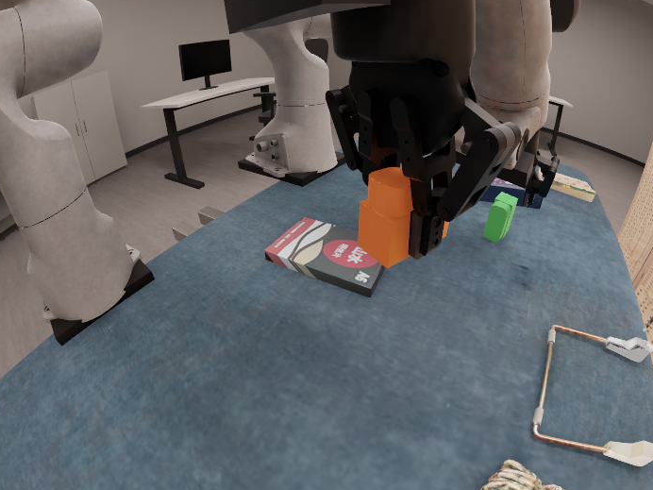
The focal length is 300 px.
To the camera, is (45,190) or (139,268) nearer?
(45,190)

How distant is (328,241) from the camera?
1.372ft

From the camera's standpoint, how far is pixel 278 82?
52.9cm

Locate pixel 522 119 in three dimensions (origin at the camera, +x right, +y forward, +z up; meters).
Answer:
(0.176, 0.217, 0.112)

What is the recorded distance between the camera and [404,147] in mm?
149

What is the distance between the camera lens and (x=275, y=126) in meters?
0.593

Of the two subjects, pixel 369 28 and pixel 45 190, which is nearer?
pixel 369 28

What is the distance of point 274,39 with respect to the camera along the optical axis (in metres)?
0.451

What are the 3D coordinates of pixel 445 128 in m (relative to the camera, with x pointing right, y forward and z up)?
(0.057, 0.130, 0.055)

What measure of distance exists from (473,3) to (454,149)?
0.084m

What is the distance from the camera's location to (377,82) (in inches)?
5.85

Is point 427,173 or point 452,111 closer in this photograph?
point 452,111

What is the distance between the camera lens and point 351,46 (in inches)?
4.55

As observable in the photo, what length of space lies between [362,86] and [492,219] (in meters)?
0.346

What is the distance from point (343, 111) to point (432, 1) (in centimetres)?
10.5

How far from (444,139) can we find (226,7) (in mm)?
131

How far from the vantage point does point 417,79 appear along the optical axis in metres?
0.126
